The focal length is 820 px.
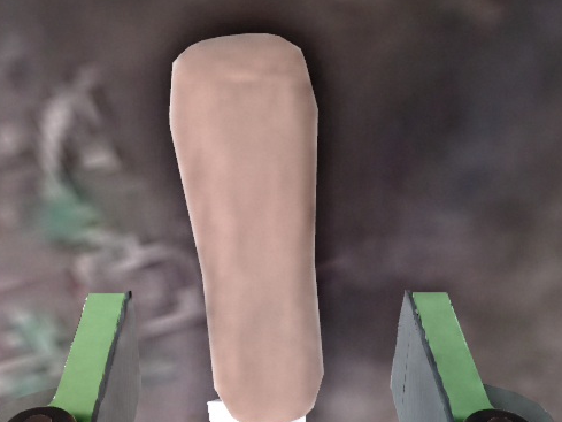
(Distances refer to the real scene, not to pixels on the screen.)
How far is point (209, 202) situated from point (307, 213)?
2.0 cm

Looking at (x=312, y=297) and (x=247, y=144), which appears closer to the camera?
(x=247, y=144)

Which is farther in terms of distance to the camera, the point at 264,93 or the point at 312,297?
the point at 312,297

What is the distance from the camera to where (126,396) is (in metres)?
0.15

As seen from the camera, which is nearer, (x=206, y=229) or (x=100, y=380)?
(x=100, y=380)

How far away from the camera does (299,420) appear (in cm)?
20.0

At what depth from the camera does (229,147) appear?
0.15 meters

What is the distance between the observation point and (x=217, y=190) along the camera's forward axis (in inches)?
5.99

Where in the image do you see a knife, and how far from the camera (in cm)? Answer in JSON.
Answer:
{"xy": [259, 222], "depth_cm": 15.6}

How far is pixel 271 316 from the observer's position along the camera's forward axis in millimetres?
170

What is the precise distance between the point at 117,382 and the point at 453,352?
0.197ft

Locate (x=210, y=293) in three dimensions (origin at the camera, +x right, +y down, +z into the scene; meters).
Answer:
(-0.014, 0.017, 0.169)

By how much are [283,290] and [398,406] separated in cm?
3.3

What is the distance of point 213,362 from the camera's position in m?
0.18

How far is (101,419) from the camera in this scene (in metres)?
0.13

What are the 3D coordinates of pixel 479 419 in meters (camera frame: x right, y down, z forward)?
(0.030, 0.032, 0.126)

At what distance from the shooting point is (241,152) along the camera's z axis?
14.8 centimetres

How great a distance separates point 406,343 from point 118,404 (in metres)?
0.06
